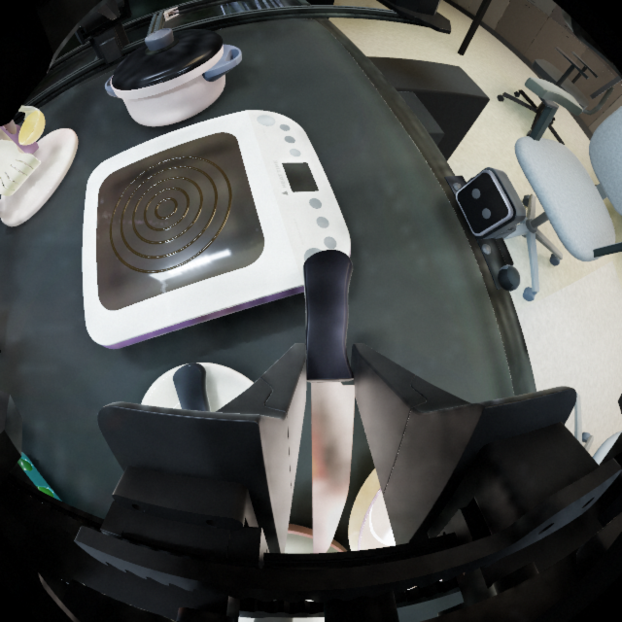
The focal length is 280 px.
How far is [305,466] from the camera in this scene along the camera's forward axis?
0.544ft

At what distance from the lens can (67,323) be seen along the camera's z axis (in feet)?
0.564

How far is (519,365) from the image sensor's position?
18.9 cm

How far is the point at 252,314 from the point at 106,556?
16.5 centimetres

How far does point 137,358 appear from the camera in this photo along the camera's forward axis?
17.2 centimetres

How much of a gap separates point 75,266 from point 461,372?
32.0cm

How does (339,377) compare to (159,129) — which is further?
(159,129)

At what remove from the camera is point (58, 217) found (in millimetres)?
189

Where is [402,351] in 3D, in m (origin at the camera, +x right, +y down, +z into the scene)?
(0.062, 0.027, 0.185)

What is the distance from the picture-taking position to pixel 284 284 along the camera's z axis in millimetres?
154

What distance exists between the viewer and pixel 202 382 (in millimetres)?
154

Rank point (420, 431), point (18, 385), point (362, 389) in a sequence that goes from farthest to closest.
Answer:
point (18, 385), point (362, 389), point (420, 431)

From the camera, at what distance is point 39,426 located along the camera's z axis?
15.1 centimetres

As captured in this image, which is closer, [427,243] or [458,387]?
[458,387]

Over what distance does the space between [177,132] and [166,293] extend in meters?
0.131

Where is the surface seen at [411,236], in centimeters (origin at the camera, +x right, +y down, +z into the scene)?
(7.7, -5.7, 20.3)

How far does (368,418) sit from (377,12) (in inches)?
22.75
